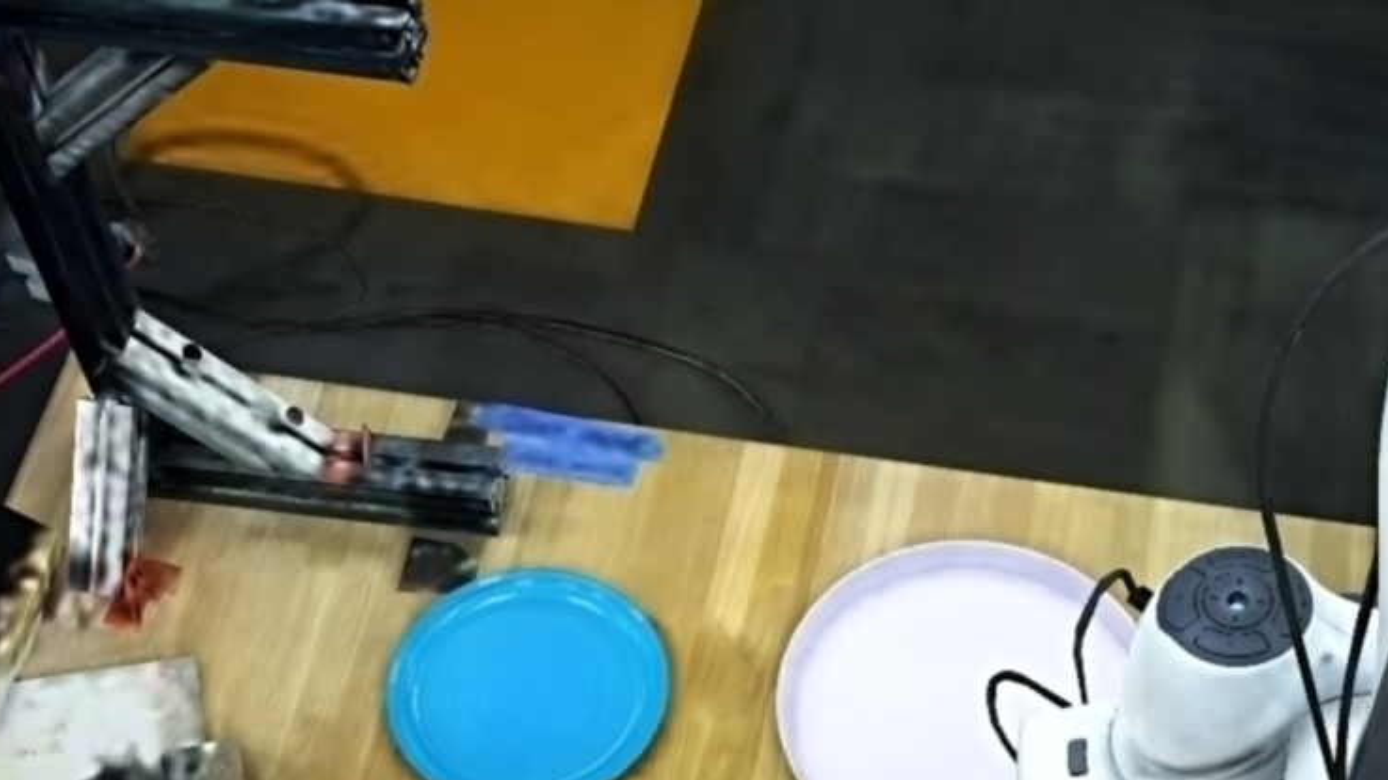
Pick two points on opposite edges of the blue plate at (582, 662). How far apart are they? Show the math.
Physical span ≈ 17.8 cm
Edge pixels: (386, 689), (668, 689)
Apparent span = 668 − 386 = 282 px
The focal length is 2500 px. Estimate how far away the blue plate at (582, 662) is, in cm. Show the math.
Distance from the camera = focal length × physical span / apparent span = 2500 × 17.8 / 282 = 157.8 cm
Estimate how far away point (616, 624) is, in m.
1.622
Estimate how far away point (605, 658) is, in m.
1.609
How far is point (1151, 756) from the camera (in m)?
1.203
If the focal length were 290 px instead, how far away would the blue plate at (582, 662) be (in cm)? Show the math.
Distance from the camera = focal length × physical span / apparent span = 290 × 17.8 / 282 = 18.3 cm
